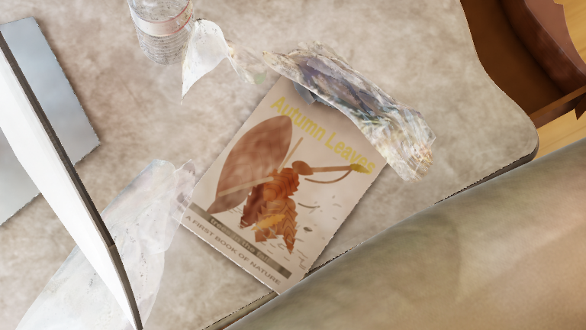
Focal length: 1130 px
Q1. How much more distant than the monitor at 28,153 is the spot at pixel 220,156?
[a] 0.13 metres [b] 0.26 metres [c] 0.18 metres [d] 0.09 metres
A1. [b]

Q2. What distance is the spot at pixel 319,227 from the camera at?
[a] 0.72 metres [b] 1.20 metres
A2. [b]

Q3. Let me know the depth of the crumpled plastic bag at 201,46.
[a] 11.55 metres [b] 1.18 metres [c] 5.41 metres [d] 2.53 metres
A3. [b]

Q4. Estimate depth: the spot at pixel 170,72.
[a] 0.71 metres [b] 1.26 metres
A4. [b]

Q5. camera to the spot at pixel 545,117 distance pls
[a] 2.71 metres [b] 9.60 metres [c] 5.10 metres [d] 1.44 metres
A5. [d]

